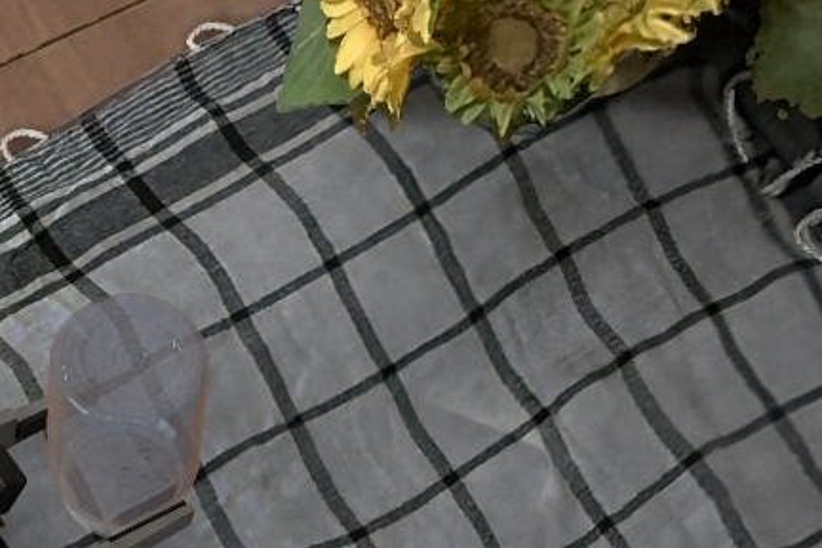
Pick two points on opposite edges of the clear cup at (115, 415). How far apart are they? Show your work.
Real size ≈ 7.0 cm
Endpoints: (47, 415), (205, 415)
Size in pixels = 205 − 47 = 158 px
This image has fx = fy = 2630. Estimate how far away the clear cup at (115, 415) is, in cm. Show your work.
Depth = focal length × real size / size in pixels = 2630 × 7.0 / 158 = 116.5 cm
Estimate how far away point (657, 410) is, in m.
1.288
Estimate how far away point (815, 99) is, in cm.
118.2
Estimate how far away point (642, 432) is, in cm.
128.4
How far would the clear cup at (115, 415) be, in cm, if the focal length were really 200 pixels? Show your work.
Depth = focal length × real size / size in pixels = 200 × 7.0 / 158 = 8.9 cm
